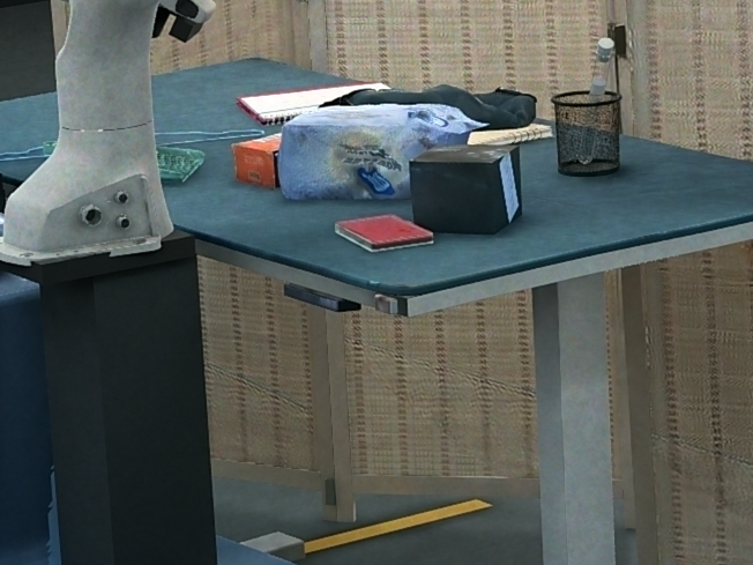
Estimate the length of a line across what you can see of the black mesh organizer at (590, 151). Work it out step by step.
Real size ≈ 7.9 cm
Edges: (556, 133), (618, 133)
Apparent size = 618 - 556 = 62 px
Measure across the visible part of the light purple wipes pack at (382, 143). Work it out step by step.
Real size ≈ 12.4 cm
Edges: (382, 104), (382, 199)
Apparent size = 199 - 104 = 95 px
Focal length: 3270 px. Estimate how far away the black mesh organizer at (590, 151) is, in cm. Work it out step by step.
Depth = focal length * real size / apparent size = 3270 * 7.9 / 62 = 416.7 cm
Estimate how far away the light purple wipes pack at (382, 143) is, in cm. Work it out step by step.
Depth = focal length * real size / apparent size = 3270 * 12.4 / 95 = 426.8 cm
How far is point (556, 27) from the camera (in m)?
4.99
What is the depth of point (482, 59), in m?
5.03
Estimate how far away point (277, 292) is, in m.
5.22
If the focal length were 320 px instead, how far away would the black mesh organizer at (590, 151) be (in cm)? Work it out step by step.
Depth = focal length * real size / apparent size = 320 * 7.9 / 62 = 40.8 cm
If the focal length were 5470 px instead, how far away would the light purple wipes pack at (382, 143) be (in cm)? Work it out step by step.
Depth = focal length * real size / apparent size = 5470 * 12.4 / 95 = 714.0 cm
